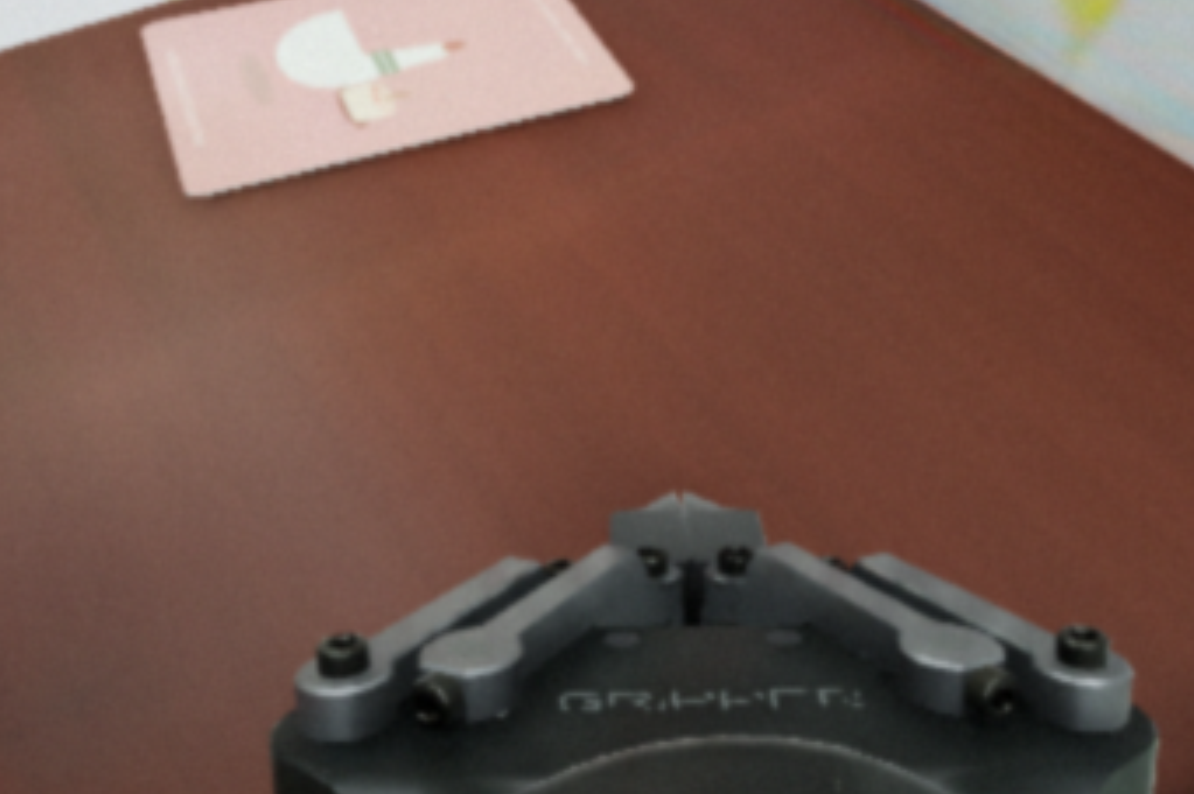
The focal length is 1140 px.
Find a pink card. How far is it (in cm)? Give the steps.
Pixel: (320, 57)
Opposite edges: (165, 112), (578, 14)
Size in the image = √((578 − 165)² + (112 − 14)²) = 424 px
Physical size ≈ 13.2 cm
Depth = focal length × physical size / size in the image = 1140 × 13.2 / 424 = 35.5 cm
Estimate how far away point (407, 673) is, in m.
0.124
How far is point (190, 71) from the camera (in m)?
0.351
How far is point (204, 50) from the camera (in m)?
0.359
